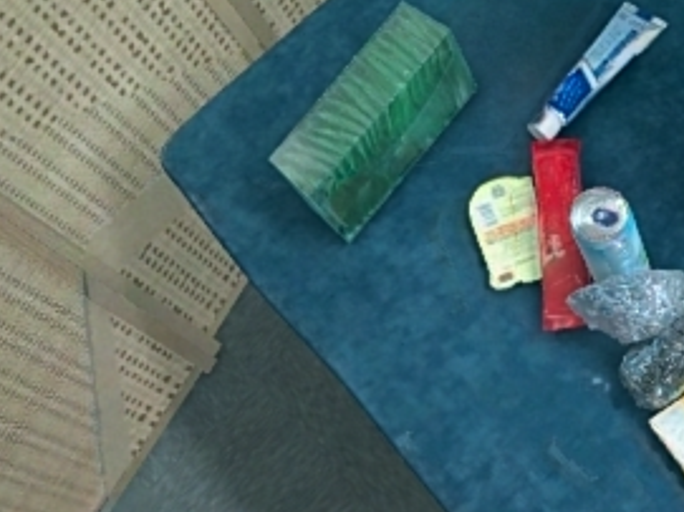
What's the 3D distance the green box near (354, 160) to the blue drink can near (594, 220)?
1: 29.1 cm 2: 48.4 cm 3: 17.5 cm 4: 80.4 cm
1
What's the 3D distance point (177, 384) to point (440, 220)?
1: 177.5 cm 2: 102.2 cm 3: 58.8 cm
2
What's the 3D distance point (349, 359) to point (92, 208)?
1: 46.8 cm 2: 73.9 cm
2
